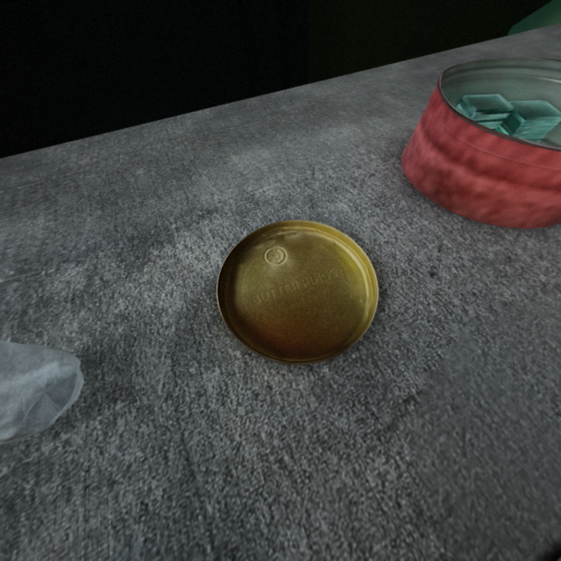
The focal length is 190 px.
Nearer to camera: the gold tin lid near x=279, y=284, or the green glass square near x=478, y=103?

The gold tin lid.

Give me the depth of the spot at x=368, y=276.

About 19.8 centimetres.

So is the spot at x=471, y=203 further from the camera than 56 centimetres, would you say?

Nope.

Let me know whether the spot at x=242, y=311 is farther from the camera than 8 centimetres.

Yep.

